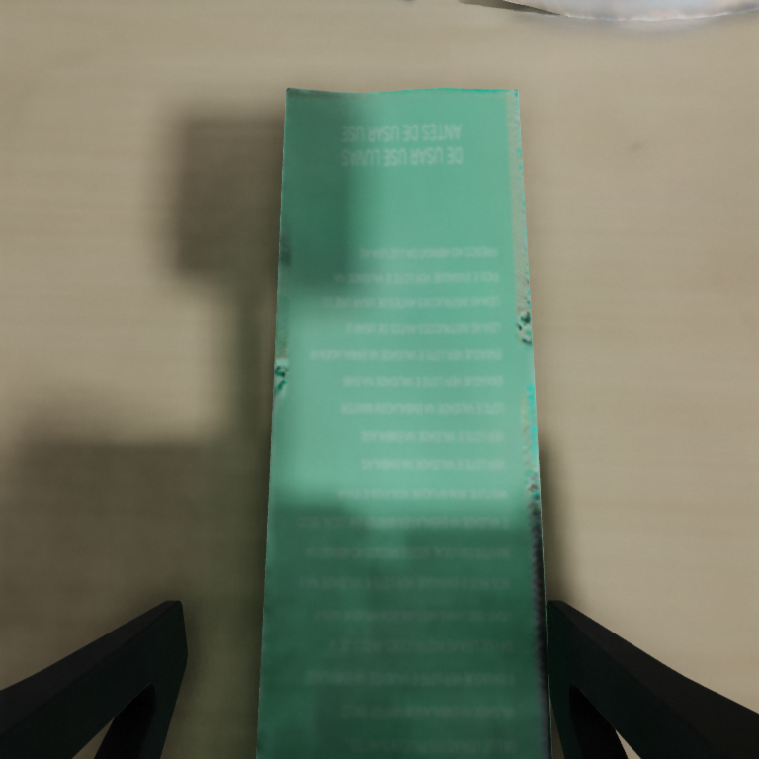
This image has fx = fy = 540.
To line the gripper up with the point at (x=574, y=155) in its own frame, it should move 5 cm to the right and 9 cm up.
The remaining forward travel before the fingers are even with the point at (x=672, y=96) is 7 cm.
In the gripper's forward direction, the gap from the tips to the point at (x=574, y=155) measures 6 cm.
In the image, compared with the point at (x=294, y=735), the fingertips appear higher.
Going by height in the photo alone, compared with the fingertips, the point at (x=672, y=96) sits higher.
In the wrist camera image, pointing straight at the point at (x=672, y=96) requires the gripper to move up.
